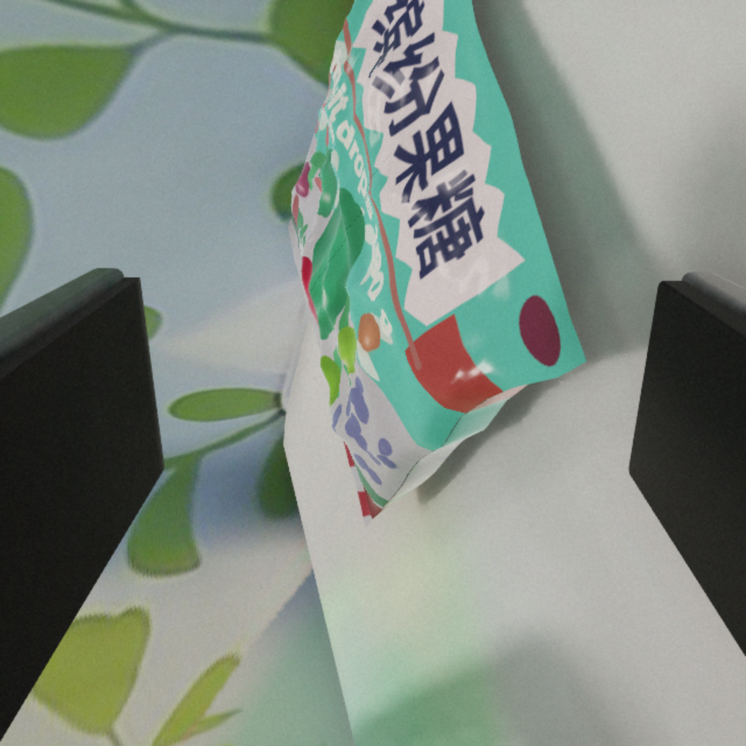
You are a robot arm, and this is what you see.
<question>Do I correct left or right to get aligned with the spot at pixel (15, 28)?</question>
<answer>left</answer>
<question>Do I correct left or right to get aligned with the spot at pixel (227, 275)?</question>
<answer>left</answer>
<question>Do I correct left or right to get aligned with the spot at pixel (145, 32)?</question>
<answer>left</answer>
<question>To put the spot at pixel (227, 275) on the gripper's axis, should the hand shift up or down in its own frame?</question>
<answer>down</answer>
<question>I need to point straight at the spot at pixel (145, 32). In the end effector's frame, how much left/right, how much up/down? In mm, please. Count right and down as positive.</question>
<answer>-70, -52</answer>
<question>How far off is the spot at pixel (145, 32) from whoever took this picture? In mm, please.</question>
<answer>192</answer>
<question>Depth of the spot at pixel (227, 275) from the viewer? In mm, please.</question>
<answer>293</answer>
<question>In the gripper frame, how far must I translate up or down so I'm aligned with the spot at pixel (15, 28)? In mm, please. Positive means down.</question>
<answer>-52</answer>
